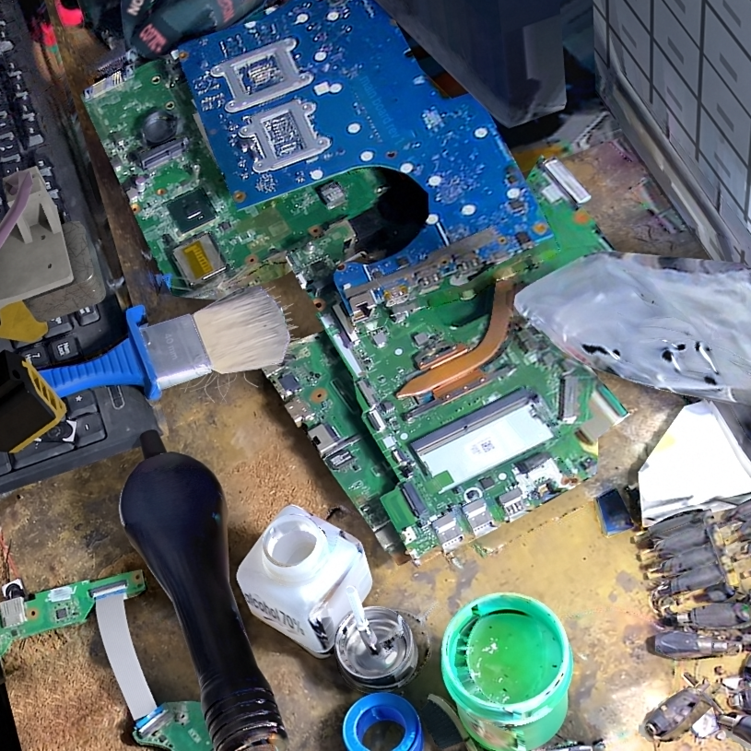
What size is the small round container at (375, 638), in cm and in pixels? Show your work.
True size ≈ 4.5 cm
Edge pixels: (365, 692), (386, 608)
Size in the image = √((386 - 365)² + (692 - 608)²) = 87 px
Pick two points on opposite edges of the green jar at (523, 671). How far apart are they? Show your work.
True size ≈ 6.4 cm
Edge pixels: (442, 671), (572, 671)
Size in the image = 572 - 442 = 130 px
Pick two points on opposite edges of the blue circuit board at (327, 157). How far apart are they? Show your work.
True size ≈ 14.9 cm
Edge pixels: (236, 207), (445, 93)
Size in the image = √((445 - 236)² + (207 - 93)²) = 238 px
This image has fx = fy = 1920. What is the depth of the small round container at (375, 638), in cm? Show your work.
Distance from the camera = focal length · true size / size in the image = 1920 · 4.5 / 87 = 99.3 cm
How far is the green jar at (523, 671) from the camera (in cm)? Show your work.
Distance from the camera = focal length · true size / size in the image = 1920 · 6.4 / 130 = 94.5 cm
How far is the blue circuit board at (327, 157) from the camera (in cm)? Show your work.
Distance from the camera = focal length · true size / size in the image = 1920 · 14.9 / 238 = 120.2 cm
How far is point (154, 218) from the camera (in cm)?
120.2
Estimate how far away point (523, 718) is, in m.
0.94
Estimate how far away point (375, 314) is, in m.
1.09
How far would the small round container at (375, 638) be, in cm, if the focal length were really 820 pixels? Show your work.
Distance from the camera = focal length · true size / size in the image = 820 · 4.5 / 87 = 42.4 cm
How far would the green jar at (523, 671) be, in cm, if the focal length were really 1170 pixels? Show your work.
Distance from the camera = focal length · true size / size in the image = 1170 · 6.4 / 130 = 57.6 cm
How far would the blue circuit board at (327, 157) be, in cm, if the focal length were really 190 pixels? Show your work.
Distance from the camera = focal length · true size / size in the image = 190 · 14.9 / 238 = 11.9 cm
